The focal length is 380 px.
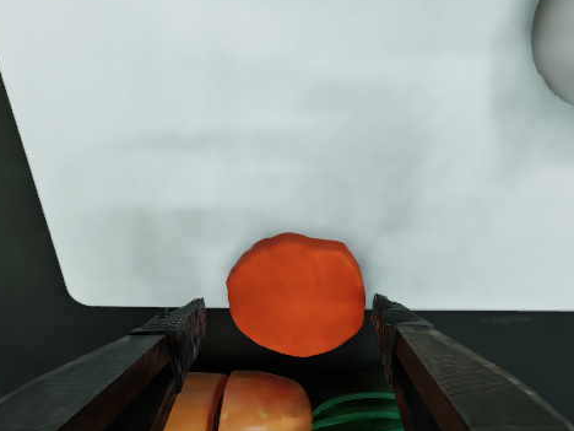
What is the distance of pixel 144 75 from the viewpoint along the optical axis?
126 millimetres

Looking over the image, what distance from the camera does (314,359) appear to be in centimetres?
18.4

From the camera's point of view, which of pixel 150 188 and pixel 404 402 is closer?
pixel 404 402

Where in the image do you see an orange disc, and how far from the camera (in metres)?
[276, 311], 0.155 metres

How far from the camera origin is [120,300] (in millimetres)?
173

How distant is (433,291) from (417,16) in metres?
0.106

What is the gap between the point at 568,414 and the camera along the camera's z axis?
7.37 inches

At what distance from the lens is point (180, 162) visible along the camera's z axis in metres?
0.140

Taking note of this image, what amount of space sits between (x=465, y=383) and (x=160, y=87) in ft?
0.403

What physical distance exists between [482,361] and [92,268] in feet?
0.487

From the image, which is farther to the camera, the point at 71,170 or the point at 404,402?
the point at 71,170

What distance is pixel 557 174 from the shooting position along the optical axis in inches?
4.97

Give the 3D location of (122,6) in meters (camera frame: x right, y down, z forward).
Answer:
(-0.050, -0.066, 0.117)

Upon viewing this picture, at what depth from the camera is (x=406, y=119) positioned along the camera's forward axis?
12.3 centimetres

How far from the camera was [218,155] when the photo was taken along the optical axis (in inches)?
5.38

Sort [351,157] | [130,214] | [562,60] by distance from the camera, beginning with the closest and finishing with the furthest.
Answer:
[562,60], [351,157], [130,214]

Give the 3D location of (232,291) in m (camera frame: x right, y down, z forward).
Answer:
(-0.019, 0.028, 0.152)

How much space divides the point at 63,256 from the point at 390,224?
133 mm
